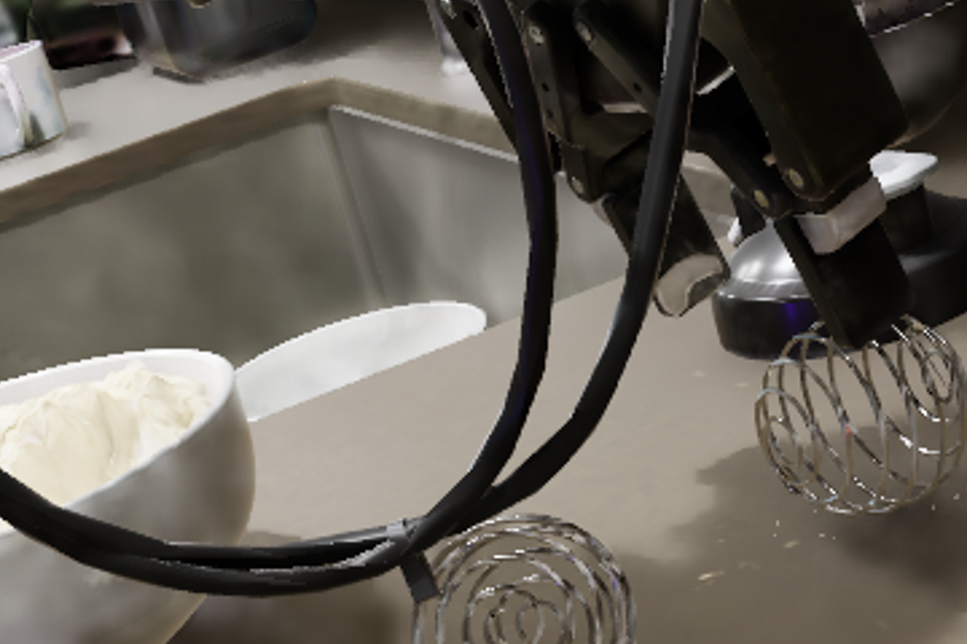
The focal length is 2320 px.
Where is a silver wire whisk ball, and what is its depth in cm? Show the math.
Pixel: (573, 532)
Edges: (410, 625), (635, 625)
Size in the image = 635 - 410 = 225 px
Physical size ≈ 5.3 cm
Distance = focal length · physical size / size in the image = 2320 · 5.3 / 225 = 54.6 cm
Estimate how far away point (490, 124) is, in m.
1.271
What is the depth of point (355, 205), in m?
1.602
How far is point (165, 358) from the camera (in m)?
0.707
